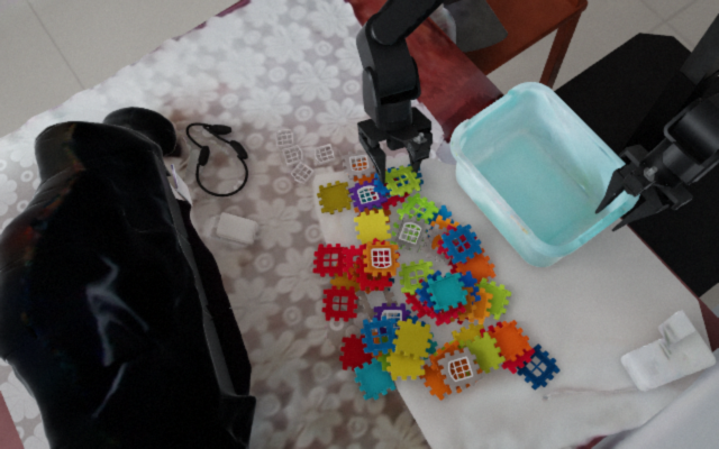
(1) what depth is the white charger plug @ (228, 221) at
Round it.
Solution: 42 in
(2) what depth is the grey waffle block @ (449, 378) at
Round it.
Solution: 37 in
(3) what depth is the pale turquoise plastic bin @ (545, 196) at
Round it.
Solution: 42 in
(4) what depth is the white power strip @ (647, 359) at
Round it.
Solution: 37 in
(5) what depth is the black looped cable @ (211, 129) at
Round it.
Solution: 45 in
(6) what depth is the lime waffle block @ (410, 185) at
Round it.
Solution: 42 in
